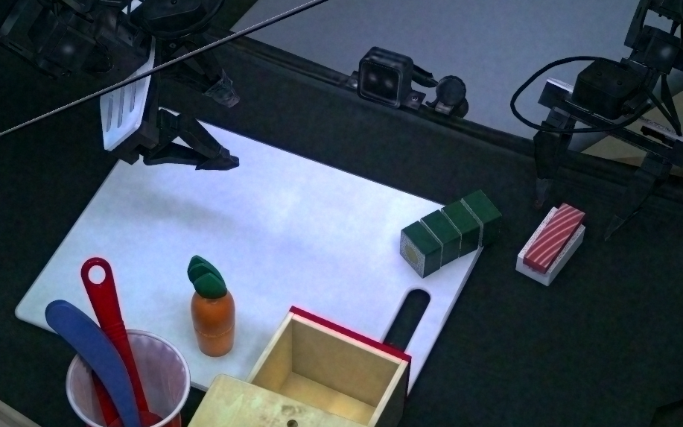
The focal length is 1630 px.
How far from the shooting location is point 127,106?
4.121 ft

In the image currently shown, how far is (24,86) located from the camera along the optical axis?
1664 millimetres

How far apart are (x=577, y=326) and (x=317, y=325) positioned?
10.40 inches

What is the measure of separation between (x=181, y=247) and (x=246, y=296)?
8.5cm

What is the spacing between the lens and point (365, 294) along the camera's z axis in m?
1.50

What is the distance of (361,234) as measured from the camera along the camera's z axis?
1543 millimetres

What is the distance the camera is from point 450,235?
1497 millimetres

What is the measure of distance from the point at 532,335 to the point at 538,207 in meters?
0.14

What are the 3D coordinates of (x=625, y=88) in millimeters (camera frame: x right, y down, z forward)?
(248, -109, 1420)

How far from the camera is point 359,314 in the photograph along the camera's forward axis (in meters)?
1.49

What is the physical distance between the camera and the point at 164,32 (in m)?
1.22

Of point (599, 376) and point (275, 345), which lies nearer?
point (275, 345)

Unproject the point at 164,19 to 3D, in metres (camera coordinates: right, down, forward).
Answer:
(-0.132, -0.144, 1.213)

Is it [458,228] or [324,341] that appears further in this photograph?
[458,228]

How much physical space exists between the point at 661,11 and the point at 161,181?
1.645 feet

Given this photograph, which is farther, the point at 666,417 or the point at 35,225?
the point at 35,225

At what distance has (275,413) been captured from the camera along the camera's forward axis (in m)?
1.30
